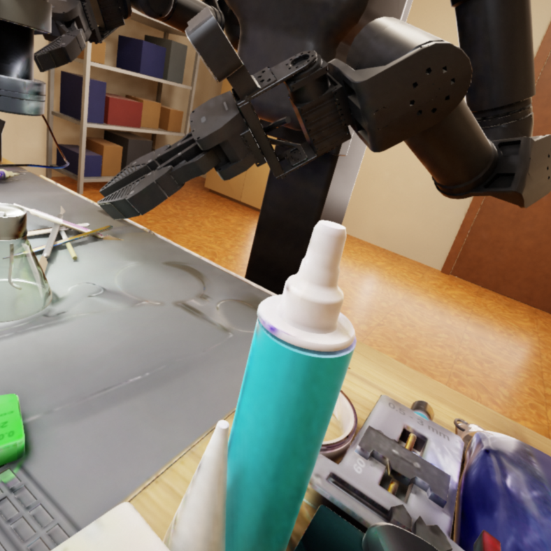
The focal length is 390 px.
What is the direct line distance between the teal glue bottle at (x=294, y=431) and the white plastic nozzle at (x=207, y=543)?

~70 millimetres.

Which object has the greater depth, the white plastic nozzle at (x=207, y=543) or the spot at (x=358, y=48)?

The spot at (x=358, y=48).

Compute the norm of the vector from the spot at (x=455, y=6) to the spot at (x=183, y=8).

~572 millimetres.

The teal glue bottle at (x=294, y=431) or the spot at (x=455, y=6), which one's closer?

The teal glue bottle at (x=294, y=431).

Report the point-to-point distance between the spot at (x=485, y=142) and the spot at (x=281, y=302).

~419 millimetres.

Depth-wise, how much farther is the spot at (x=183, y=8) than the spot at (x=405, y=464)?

~539 millimetres.

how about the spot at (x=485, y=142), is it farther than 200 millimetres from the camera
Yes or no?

Yes.

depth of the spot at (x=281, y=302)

~169 millimetres.

